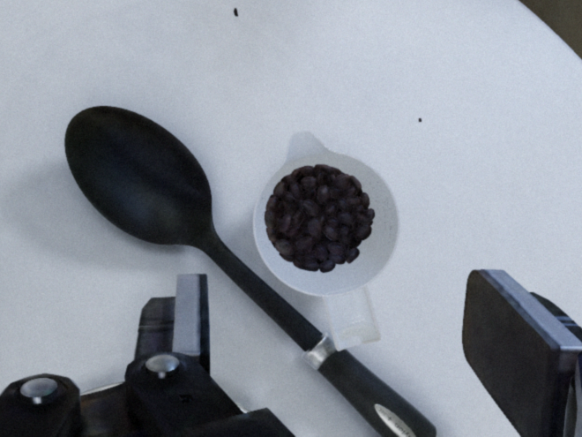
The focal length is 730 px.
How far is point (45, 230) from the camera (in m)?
0.51
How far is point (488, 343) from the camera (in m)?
0.15
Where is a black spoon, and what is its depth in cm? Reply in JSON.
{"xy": [150, 168], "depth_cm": 50.3}
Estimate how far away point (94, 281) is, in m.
0.51
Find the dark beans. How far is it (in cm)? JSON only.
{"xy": [337, 191], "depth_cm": 46.9}
